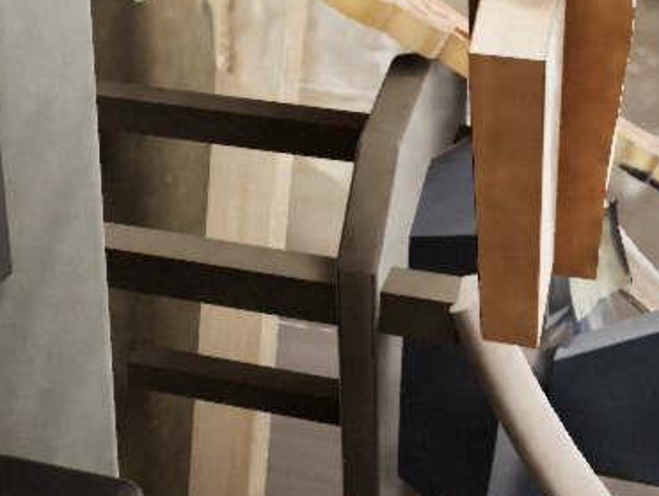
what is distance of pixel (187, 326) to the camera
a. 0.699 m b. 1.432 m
b. 1.432 m
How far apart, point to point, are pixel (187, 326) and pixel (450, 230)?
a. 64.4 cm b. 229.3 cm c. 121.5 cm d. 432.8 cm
a. 64.4 cm
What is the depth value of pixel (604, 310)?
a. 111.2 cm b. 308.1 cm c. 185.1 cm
a. 111.2 cm
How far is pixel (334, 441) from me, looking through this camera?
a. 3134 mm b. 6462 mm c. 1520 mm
c. 1520 mm
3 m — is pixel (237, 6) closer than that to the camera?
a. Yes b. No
a. Yes
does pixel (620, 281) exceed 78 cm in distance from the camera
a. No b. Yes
b. Yes
